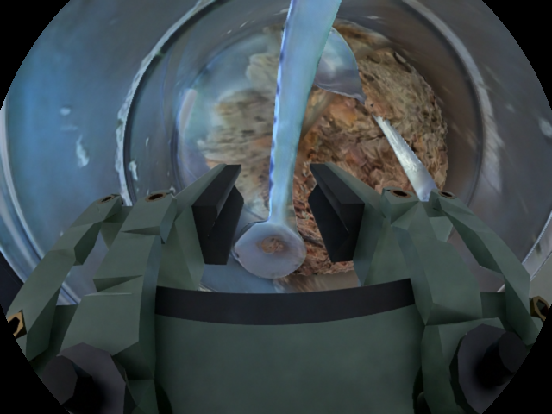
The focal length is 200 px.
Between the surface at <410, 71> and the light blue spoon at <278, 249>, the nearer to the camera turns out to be the surface at <410, 71>.
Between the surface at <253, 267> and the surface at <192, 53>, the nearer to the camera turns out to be the surface at <192, 53>.
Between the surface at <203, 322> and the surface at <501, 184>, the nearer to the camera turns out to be the surface at <203, 322>.
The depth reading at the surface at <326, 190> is 6.9 cm.
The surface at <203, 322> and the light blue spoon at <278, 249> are 17.9 cm apart.
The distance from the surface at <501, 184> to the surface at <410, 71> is 9.7 cm.
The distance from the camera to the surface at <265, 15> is 7.8 cm.
